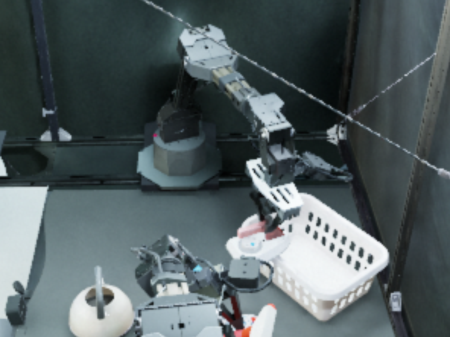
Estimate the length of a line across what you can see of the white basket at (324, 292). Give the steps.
Actual span ≈ 20.0 cm
Opposite edges: (294, 298), (348, 221)
Apparent span = √((348 - 294)² + (298 - 221)²) = 94 px
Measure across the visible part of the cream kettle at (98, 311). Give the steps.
Actual span ≈ 12.0 cm
Opposite edges: (73, 334), (121, 291)
Apparent span = √((121 - 73)² + (334 - 291)²) = 64 px
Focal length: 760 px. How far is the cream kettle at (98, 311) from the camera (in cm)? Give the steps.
Distance from the camera = focal length × actual span / apparent span = 760 × 12.0 / 64 = 142.5 cm
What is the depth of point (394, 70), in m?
1.57
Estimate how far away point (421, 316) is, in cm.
142.3
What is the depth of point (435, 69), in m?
1.24
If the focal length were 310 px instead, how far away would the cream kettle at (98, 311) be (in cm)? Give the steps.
Distance from the camera = focal length × actual span / apparent span = 310 × 12.0 / 64 = 58.1 cm
